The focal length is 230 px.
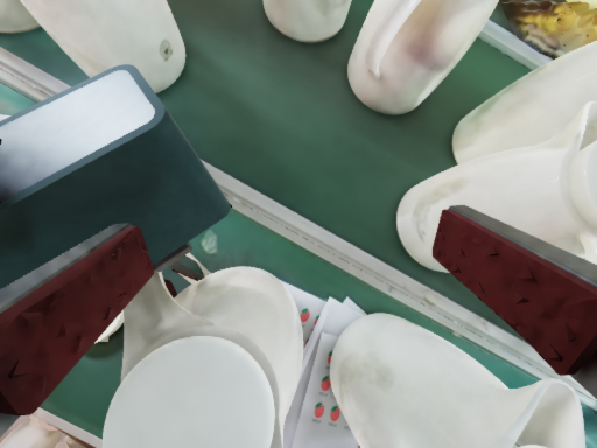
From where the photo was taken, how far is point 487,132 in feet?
1.12

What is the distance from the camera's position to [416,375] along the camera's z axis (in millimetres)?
197

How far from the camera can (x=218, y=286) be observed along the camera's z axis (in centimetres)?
18.9

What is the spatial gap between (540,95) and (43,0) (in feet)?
1.80

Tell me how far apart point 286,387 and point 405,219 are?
0.28 m

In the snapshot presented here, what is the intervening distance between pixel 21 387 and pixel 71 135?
8.1 cm

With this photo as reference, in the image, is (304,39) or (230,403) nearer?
(230,403)

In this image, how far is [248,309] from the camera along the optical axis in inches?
6.47

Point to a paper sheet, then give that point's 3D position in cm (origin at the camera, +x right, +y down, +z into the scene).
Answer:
[336,316], at (5.4, 13.2, 33.1)

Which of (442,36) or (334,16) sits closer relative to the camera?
(442,36)

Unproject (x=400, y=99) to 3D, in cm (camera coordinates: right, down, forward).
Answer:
(15.9, -19.4, 36.2)

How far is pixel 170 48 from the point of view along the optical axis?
32.5 centimetres

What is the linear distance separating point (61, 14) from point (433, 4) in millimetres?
390

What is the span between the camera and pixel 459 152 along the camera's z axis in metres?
0.39

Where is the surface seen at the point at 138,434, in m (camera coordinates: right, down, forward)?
(-0.078, 0.103, 0.113)

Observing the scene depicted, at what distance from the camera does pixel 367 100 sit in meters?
0.39

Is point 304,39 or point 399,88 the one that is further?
point 304,39

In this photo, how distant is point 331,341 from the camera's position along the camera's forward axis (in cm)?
32.2
